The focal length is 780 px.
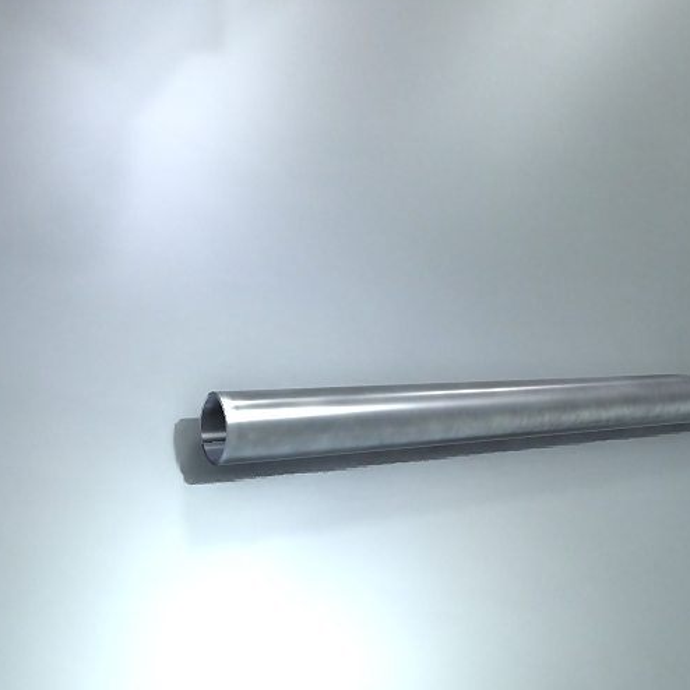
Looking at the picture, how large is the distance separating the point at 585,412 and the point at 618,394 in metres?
0.019

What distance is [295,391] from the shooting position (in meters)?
0.223

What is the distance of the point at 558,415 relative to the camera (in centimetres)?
27.0

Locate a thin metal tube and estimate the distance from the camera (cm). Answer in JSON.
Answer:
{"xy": [266, 437], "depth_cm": 21.1}

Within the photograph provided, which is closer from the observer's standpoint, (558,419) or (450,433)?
(450,433)

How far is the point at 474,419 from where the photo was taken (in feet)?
0.821

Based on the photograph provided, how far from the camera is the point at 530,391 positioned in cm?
26.6

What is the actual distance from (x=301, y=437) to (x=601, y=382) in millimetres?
129

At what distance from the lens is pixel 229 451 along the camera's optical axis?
0.207 metres

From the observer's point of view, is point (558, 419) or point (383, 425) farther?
point (558, 419)

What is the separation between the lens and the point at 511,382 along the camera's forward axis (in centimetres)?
26.9

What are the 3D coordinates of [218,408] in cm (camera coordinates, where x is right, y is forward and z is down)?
(-3.6, 22.3, 1.8)

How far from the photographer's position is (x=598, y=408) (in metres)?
0.281

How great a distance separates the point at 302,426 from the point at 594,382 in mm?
125

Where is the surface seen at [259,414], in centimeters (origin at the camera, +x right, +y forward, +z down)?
(-2.3, 21.1, 1.9)

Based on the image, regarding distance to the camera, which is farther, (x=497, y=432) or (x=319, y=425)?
(x=497, y=432)

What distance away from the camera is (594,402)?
11.02 inches
